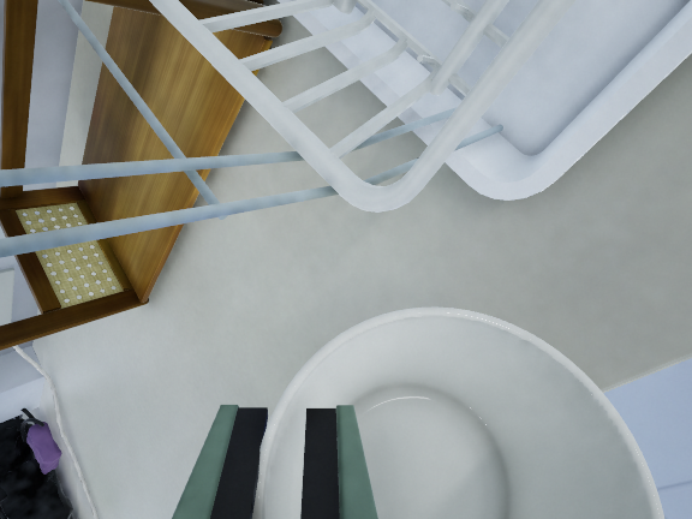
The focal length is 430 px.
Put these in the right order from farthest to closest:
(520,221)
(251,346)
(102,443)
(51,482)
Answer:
(51,482) → (102,443) → (251,346) → (520,221)

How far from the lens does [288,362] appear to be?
1.266 feet

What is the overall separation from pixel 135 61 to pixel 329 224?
10.72 inches

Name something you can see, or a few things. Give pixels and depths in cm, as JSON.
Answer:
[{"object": "thin rectangular panel", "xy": [4, 314], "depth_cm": 84.3}]

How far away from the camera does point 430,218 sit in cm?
26.4

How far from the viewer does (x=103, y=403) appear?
76.2cm

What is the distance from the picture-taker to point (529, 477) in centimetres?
14.6

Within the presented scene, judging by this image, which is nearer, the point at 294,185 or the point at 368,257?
the point at 368,257

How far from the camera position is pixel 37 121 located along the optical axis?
1.834ft

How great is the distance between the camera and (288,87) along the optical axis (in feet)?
1.019

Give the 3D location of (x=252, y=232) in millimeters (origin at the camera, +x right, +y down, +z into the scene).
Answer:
(-84, -24, 376)

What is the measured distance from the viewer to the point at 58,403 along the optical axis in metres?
0.974

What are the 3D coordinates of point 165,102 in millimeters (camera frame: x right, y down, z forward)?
(-170, -147, 390)

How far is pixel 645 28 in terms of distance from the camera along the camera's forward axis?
18.0 centimetres

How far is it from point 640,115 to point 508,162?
0.179 ft

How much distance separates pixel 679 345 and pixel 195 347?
0.444 m

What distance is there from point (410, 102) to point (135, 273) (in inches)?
17.91

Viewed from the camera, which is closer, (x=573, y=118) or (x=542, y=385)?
(x=542, y=385)
